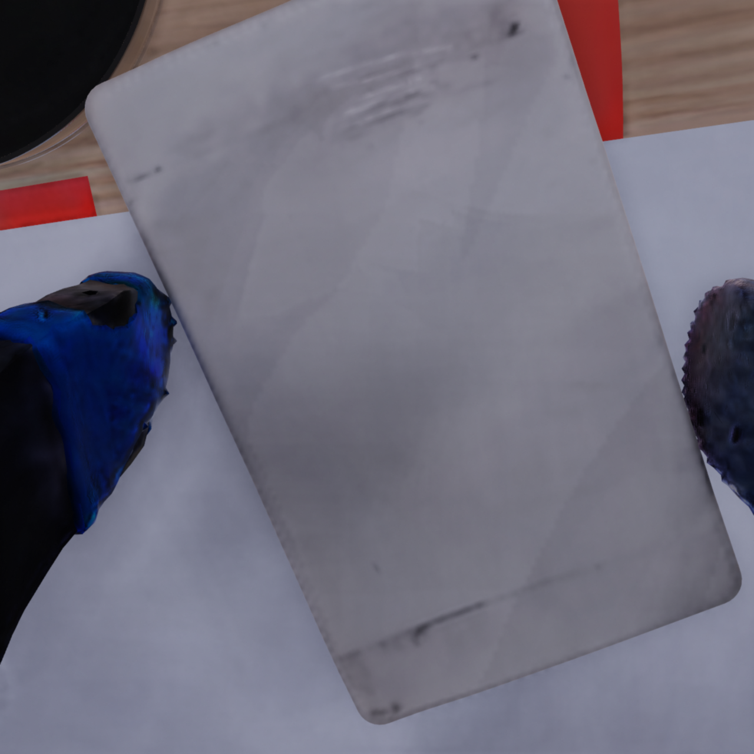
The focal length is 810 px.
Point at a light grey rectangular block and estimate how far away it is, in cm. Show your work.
Pixel: (297, 186)
Edges: (219, 408), (638, 254)
Apparent size = √((638 - 219)² + (408 - 254)²) = 446 px
True size ≈ 6.1 cm
Distance = focal length × true size / apparent size = 810 × 6.1 / 446 = 11.1 cm
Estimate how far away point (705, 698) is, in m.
0.18
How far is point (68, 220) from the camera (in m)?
0.15
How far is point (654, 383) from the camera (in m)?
0.11
